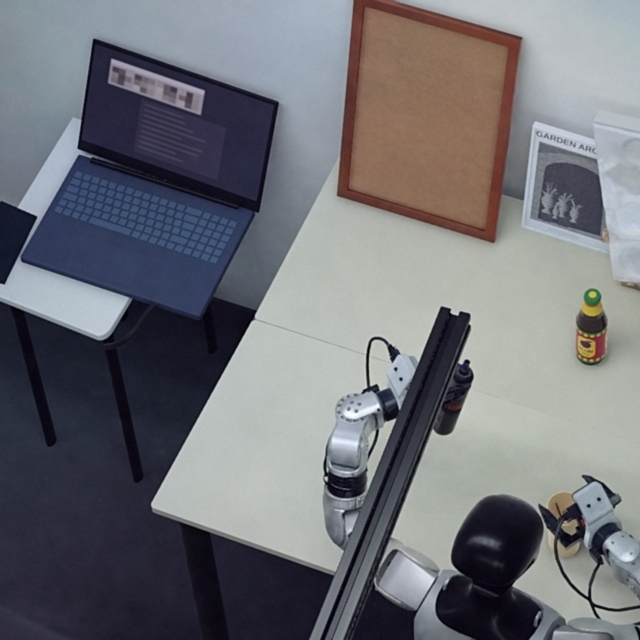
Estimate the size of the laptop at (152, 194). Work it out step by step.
Actual span ≈ 41.5 cm
Edge pixels: (119, 294), (193, 72)
Span in pixels = √((193 − 119)² + (294 − 72)²) = 234 px
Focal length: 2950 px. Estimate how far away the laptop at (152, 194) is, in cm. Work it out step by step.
Depth = focal length × actual span / span in pixels = 2950 × 41.5 / 234 = 523.2 cm
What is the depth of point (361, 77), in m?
4.943
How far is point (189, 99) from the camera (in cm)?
524.2
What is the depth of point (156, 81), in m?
5.251
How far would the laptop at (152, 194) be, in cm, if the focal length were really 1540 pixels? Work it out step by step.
Depth = focal length × actual span / span in pixels = 1540 × 41.5 / 234 = 273.1 cm
